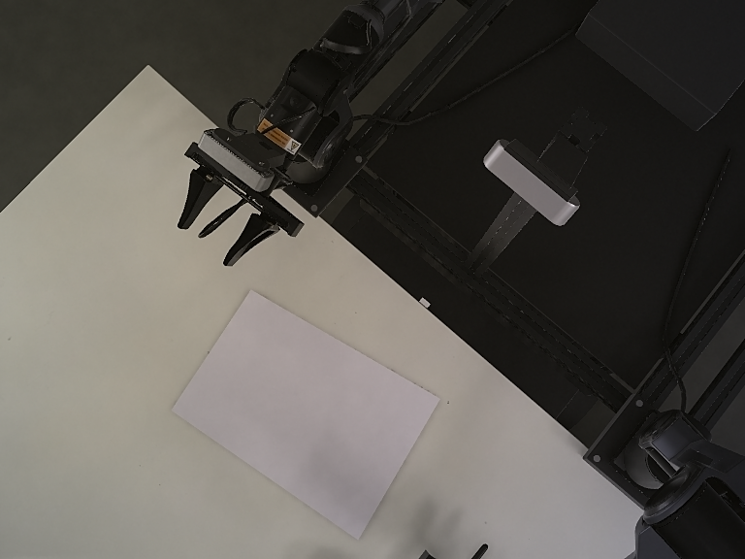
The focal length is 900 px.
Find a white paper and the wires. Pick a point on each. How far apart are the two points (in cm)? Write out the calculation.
White paper: pixel (287, 422), depth ≈ 118.2 cm
Wires: pixel (693, 243), depth ≈ 128.0 cm
Gap across the image ≈ 61.8 cm
Depth gap = 128.0 − 118.2 = 9.8 cm
Straight-line distance = √(gap across the image² + depth gap²) = √(61.8² + 9.8²) = 62.6 cm
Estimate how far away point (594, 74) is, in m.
1.332
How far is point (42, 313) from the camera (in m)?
1.195
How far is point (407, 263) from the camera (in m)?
1.806
